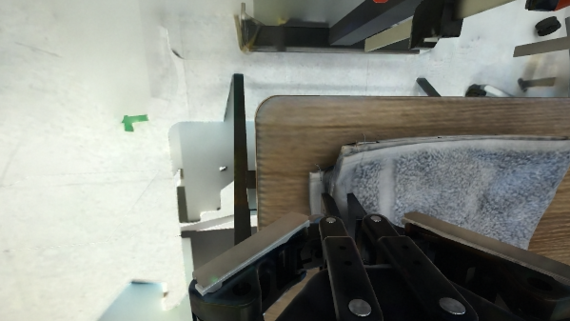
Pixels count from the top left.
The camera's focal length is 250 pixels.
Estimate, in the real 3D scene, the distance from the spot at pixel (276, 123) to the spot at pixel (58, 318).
Roughly 125.3 cm.
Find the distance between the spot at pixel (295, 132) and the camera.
Roughly 17.5 cm.
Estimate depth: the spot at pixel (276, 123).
Roughly 17.1 cm.
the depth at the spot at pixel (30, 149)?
Roughly 77.2 cm.
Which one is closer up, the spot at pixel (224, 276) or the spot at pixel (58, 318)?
The spot at pixel (224, 276).
